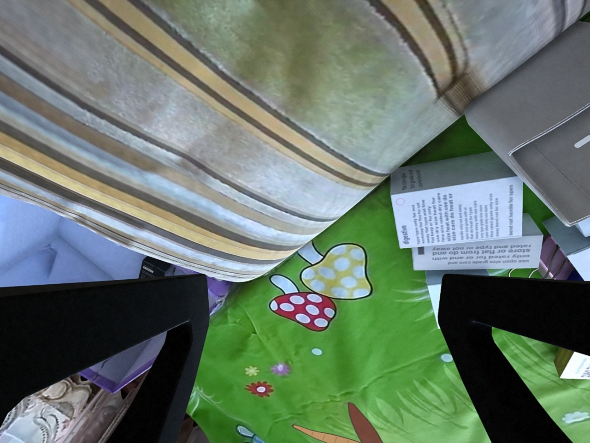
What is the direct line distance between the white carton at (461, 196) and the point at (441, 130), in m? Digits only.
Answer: 0.039
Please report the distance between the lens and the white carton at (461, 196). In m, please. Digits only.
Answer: 0.184
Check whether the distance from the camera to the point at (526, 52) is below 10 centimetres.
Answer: no
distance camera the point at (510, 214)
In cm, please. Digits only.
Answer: 18.2
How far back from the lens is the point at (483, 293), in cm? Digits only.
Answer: 6.9
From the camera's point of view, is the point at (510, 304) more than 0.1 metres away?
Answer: no
